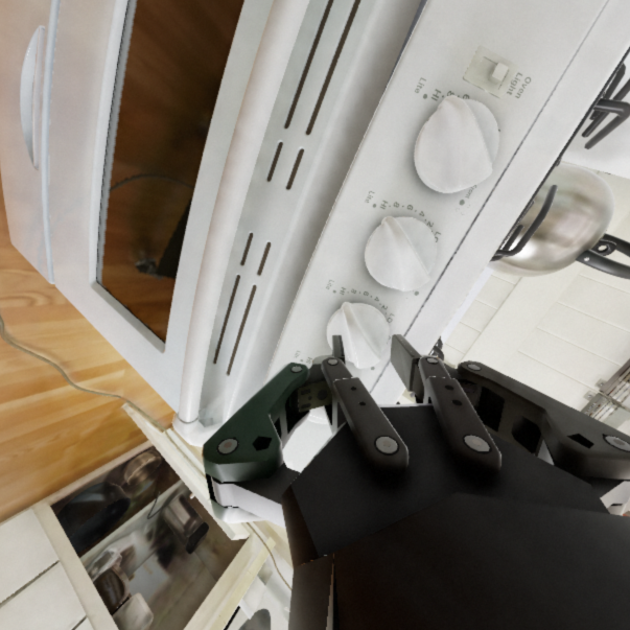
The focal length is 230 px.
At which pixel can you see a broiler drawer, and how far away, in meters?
(29, 53), 0.362 meters

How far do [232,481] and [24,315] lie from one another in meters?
1.02

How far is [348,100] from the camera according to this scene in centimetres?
17.0

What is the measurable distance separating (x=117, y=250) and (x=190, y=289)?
0.18 meters

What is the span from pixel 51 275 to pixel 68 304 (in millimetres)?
396

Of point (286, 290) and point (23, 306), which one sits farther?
point (23, 306)

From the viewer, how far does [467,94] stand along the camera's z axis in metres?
0.14

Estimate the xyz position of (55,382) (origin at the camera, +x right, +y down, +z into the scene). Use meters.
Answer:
(-0.906, 0.232, 0.852)

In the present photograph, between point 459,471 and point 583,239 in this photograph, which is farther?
point 583,239

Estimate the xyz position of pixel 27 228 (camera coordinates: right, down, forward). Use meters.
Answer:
(-0.560, -0.173, 0.466)

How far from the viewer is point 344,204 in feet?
0.55

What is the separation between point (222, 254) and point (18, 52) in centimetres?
59.0

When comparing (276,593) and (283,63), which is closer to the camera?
(283,63)

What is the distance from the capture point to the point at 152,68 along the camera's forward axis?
0.26 meters

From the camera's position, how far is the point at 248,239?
0.720 feet

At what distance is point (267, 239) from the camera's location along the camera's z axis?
20.7cm

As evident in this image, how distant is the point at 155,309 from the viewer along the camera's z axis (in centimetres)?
32.5

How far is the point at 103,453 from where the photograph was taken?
119.8 cm

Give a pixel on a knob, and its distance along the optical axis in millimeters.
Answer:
(452, 164), 137 millimeters
